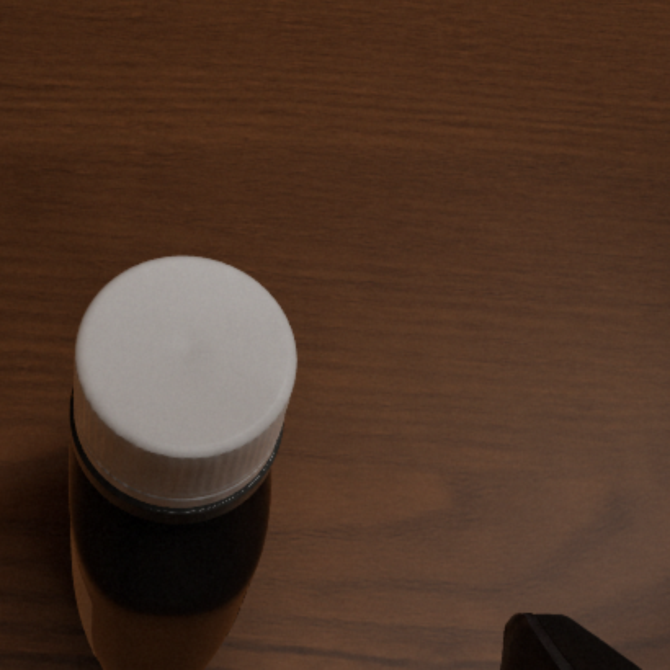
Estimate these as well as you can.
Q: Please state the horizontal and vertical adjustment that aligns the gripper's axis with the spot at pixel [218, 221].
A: 23 millimeters to the right; 46 millimeters down
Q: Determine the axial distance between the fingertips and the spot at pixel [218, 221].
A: 196 millimeters
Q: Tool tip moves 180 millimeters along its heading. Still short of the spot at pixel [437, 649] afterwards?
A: No
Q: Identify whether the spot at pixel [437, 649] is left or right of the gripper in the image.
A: Right
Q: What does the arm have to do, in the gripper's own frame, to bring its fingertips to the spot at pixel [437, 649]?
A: 64 millimeters to the right; 107 millimeters down; 113 millimeters forward
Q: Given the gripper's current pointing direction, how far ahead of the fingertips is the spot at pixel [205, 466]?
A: 51 millimeters
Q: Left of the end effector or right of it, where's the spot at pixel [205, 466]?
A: Right
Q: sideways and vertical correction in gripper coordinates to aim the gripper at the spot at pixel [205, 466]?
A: 11 millimeters to the right; 17 millimeters down
